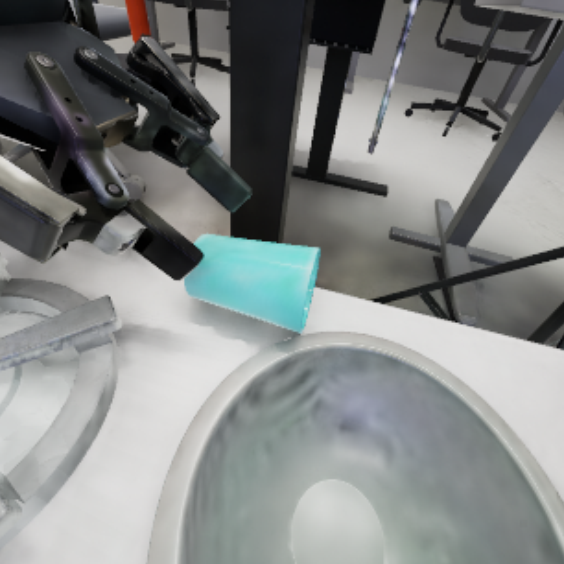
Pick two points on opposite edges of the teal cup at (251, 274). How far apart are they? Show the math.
True size ≈ 3.9 cm
Endpoints: (242, 313), (260, 241)
Size in pixels = √((260 − 242)² + (313 − 241)²) = 74 px
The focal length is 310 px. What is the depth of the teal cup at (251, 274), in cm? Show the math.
Distance from the camera = focal length × true size / size in pixels = 310 × 3.9 / 74 = 16.3 cm
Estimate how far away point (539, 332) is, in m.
0.518
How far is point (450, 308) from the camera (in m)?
0.826
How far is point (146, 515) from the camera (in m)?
0.112
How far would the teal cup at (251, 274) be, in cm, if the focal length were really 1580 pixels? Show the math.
Distance from the camera = focal length × true size / size in pixels = 1580 × 3.9 / 74 = 83.3 cm
